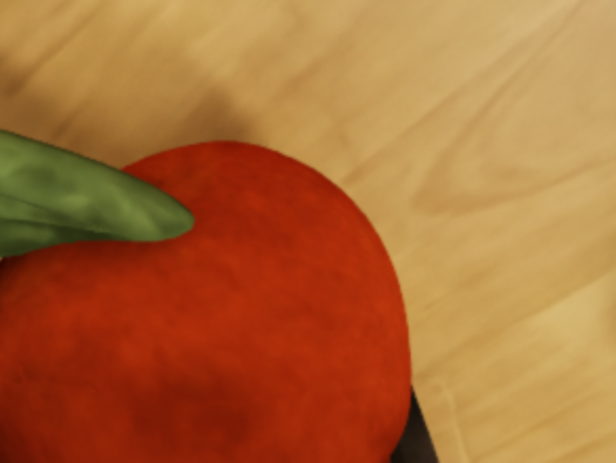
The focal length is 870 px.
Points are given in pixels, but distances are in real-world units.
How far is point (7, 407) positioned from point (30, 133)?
0.381 ft

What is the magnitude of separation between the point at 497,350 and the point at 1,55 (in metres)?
0.169

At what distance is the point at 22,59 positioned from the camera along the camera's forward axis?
212mm

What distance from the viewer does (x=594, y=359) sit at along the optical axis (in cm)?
28.2

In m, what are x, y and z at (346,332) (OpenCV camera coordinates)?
(0.005, 0.014, 0.127)

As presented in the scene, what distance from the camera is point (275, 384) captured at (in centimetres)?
11.8

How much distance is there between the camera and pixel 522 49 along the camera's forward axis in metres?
0.229

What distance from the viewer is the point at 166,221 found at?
12.9 centimetres

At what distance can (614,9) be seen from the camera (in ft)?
0.744

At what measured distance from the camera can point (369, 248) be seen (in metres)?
0.145

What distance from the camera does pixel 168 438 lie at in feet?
0.375

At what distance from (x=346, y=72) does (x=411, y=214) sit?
46mm

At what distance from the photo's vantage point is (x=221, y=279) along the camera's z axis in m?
0.125

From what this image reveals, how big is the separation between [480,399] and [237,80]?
0.132 metres

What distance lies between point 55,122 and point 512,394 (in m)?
0.165

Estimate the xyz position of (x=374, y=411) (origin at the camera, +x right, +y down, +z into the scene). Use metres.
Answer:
(0.009, 0.026, 0.126)

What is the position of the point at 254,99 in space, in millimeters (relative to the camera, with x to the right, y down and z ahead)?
(-14, -34, 225)

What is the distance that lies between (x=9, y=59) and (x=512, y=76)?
12.7 cm
